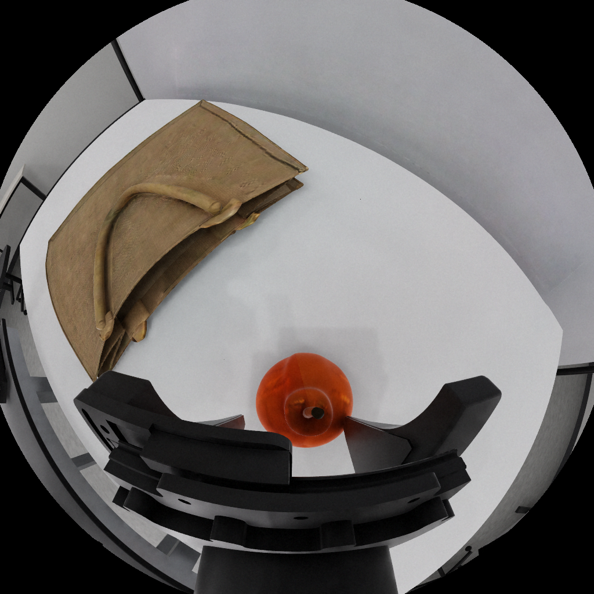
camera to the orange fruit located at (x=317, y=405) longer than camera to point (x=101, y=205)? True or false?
False
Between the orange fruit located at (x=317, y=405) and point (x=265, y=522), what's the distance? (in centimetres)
Approx. 10.1 centimetres
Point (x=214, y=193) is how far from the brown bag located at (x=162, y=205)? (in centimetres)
Approx. 6.7 centimetres
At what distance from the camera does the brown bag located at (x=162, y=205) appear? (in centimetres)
Approx. 20.0 centimetres
